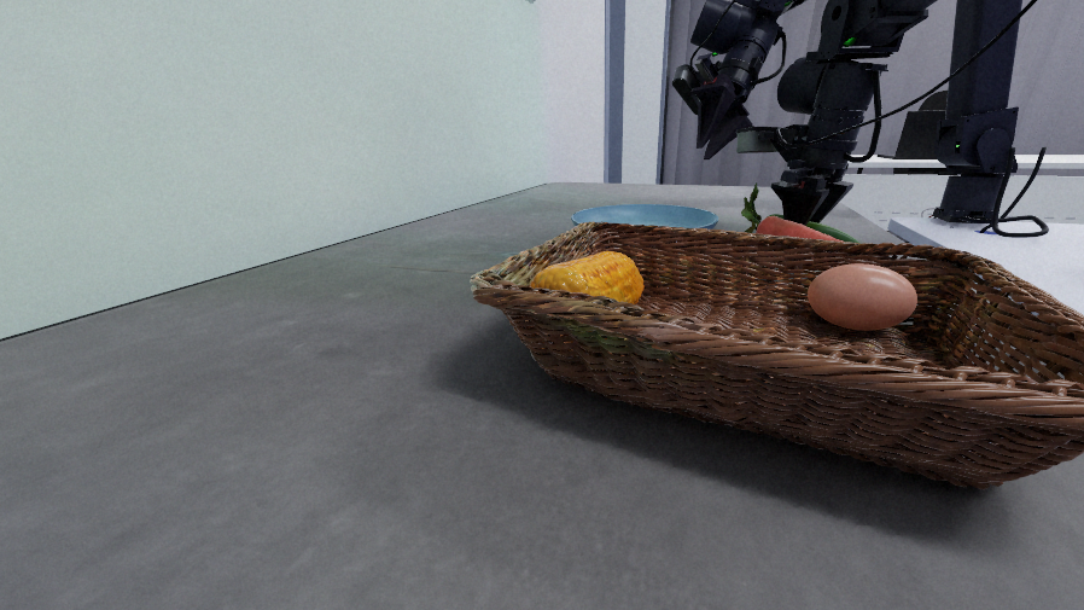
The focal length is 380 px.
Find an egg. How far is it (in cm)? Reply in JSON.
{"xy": [869, 286], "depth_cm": 23.8}
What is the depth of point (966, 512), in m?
0.15
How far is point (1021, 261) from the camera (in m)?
0.42
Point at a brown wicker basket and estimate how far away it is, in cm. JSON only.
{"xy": [823, 371], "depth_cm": 13.4}
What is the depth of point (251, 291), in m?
0.39
